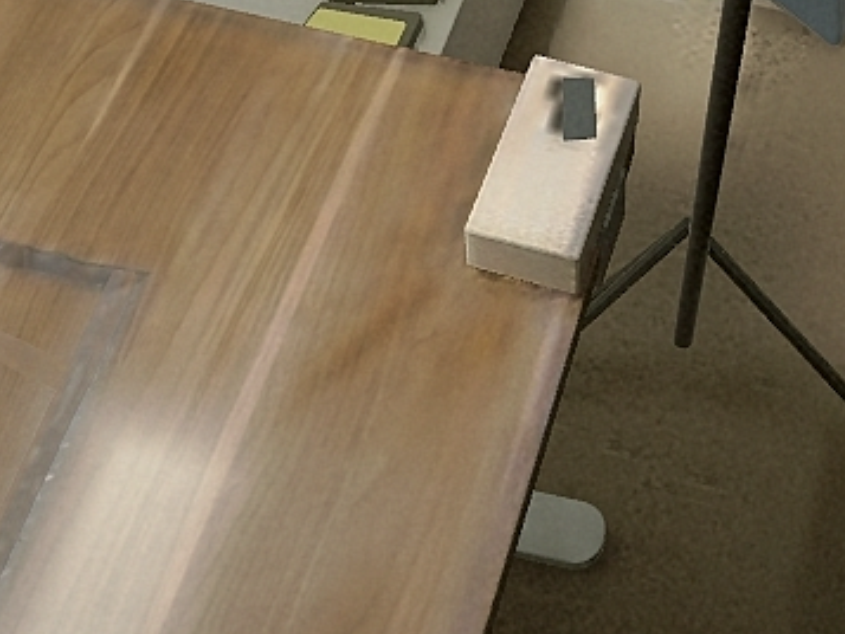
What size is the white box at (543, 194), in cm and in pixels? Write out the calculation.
Real span ≈ 14.4 cm
Opposite edges: (515, 278), (588, 68)
Apparent span = √((588 − 515)² + (278 − 68)²) = 222 px
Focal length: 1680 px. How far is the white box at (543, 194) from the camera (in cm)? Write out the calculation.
Depth = focal length × real span ÷ apparent span = 1680 × 14.4 ÷ 222 = 109.0 cm
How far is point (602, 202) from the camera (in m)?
1.025
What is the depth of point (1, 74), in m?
1.117
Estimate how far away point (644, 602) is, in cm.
181.7
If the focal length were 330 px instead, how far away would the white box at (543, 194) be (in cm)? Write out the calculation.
Depth = focal length × real span ÷ apparent span = 330 × 14.4 ÷ 222 = 21.4 cm
